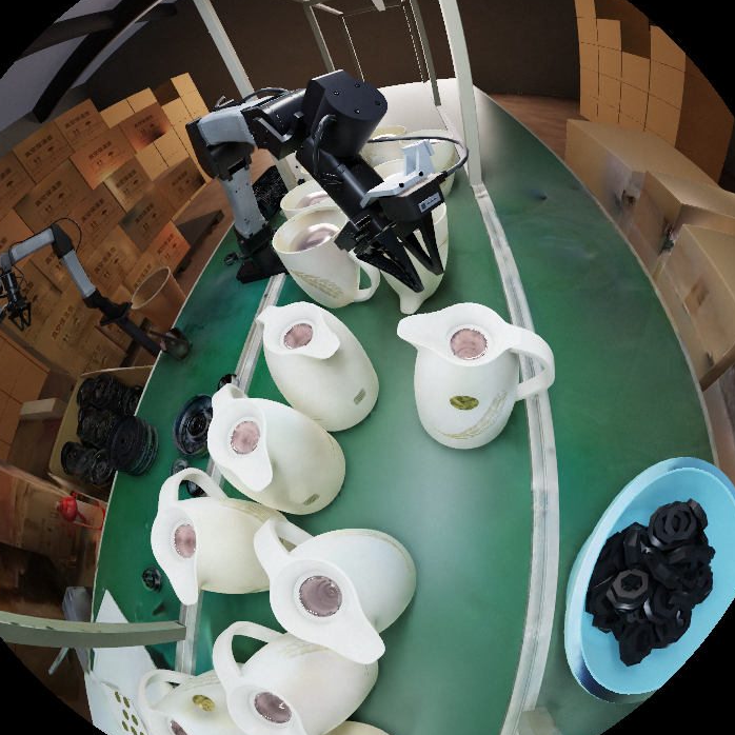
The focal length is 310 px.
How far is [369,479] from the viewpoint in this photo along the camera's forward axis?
1.512 feet

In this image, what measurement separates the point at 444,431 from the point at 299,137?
39.8 centimetres

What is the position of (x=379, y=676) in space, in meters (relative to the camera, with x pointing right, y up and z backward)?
(0.024, -0.446, -0.290)

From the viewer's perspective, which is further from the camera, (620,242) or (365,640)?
(620,242)

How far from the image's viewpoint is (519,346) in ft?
0.977

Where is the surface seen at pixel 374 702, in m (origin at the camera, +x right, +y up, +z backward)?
(0.019, -0.492, -0.263)

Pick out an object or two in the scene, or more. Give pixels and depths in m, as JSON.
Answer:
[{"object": "white kettle", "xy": [478, 339], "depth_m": 0.349}, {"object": "grey metal post", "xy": [160, 634], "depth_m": 0.298}]

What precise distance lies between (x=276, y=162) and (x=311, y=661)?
43.91 inches

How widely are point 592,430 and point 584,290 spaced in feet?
1.003

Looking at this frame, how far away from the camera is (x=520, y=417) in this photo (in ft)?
1.474

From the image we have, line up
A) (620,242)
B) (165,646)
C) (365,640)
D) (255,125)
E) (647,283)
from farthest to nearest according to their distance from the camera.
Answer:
(620,242) → (647,283) → (165,646) → (255,125) → (365,640)

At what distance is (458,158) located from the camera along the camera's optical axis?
0.936 meters

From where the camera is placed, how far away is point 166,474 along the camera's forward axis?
1.775 ft

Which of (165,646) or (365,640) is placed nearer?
(365,640)

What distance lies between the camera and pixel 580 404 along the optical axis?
0.424 m

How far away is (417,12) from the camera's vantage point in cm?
85.6

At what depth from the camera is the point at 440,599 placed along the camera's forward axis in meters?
0.341

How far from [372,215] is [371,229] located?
0.049 ft
